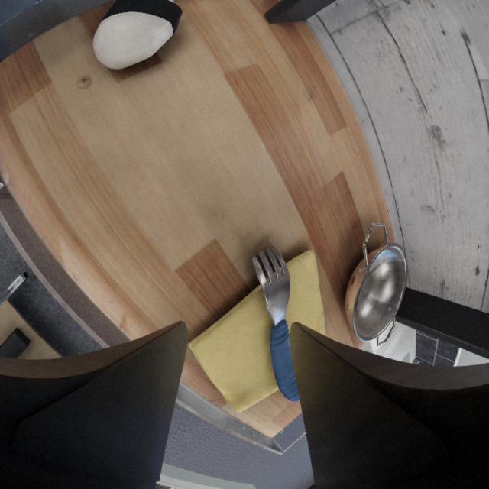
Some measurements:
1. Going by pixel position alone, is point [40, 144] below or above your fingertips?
Above
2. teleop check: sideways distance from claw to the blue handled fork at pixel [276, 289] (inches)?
Right by 0.9 in
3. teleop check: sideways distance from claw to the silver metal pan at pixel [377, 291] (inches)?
Right by 5.7 in
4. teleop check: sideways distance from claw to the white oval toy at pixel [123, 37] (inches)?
Left by 2.1 in
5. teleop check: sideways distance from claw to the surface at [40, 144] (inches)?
Left by 4.1 in
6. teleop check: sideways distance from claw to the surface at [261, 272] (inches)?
Right by 0.5 in
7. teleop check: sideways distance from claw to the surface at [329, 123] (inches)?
Right by 2.8 in
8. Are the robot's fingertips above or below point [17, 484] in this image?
Above
